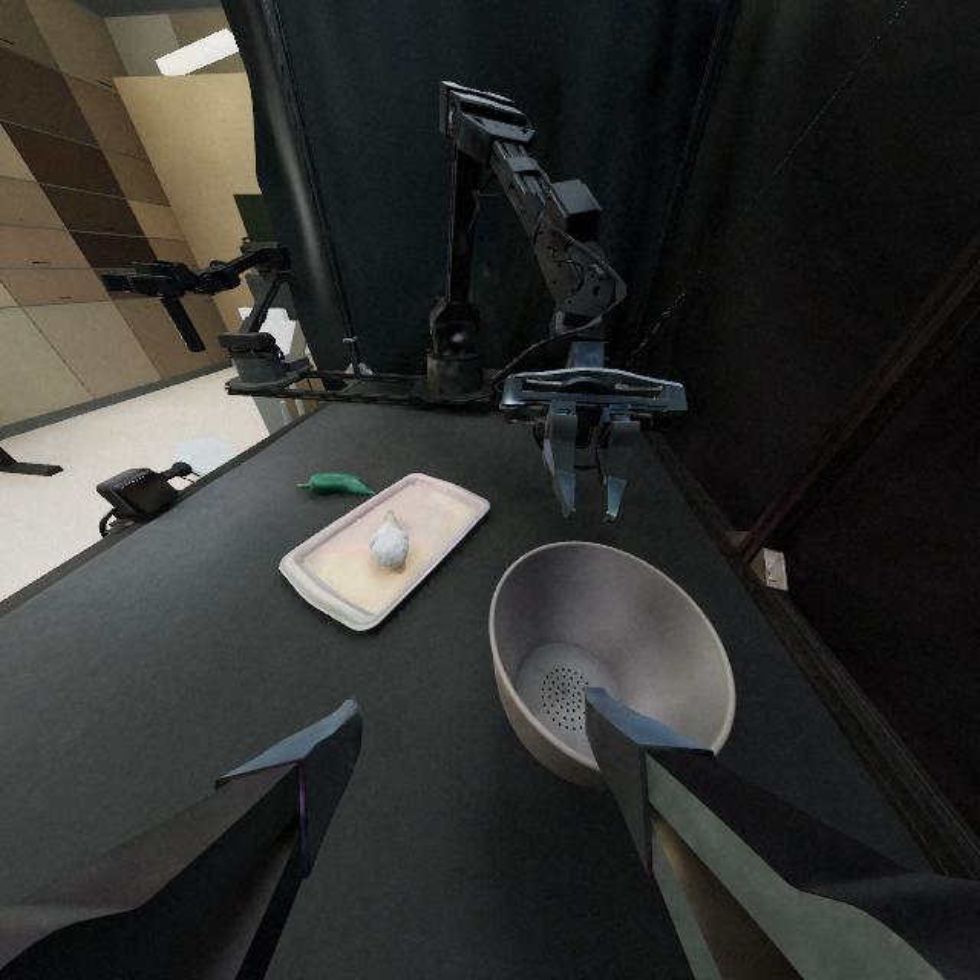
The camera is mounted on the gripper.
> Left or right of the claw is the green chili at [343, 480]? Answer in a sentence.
Compared with the jaws, the green chili at [343, 480] is off to the left.
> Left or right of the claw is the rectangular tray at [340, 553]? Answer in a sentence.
Compared with the jaws, the rectangular tray at [340, 553] is off to the left.
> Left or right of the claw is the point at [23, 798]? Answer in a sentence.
Compared with the jaws, the point at [23, 798] is off to the left.
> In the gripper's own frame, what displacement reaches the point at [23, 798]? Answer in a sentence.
You'd move 284 mm to the left, 110 mm down and 99 mm forward.
